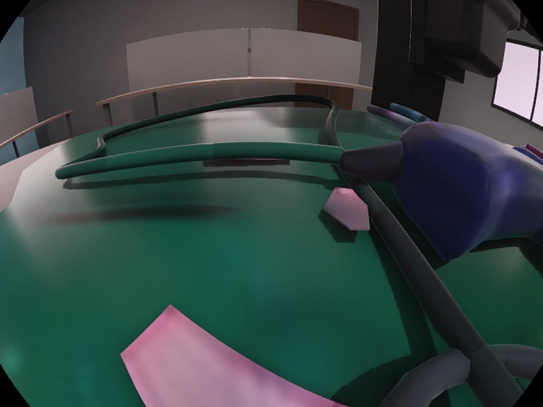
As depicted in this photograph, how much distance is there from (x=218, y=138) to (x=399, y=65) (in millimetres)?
581

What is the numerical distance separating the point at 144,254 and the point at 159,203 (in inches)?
0.75

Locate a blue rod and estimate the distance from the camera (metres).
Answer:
[421,119], 0.137 metres

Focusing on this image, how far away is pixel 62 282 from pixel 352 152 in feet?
0.246

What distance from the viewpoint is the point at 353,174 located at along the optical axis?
0.177ft

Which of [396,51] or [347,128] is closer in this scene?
[347,128]

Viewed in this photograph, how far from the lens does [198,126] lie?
0.121m

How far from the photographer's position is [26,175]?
7.6 cm

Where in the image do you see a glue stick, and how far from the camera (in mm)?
[398, 117], 148 mm

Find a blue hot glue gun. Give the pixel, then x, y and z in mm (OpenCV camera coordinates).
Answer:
(457, 210), at (31, 1, 27)

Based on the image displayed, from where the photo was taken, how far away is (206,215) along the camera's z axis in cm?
4.9

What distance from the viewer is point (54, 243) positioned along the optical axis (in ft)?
0.120

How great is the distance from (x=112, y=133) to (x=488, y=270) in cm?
18.8

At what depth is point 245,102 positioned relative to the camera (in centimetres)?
12.6

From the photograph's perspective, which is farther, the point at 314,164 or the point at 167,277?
the point at 314,164

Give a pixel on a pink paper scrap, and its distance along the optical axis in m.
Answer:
[354, 209], 0.046 m

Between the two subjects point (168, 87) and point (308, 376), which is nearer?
point (308, 376)

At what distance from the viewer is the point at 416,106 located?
16.96 inches

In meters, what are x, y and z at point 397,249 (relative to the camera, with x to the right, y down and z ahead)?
(0.023, 0.008, 0.034)

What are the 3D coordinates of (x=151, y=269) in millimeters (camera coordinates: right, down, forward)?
(-22, 12, 35)

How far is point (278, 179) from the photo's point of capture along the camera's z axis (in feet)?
0.213
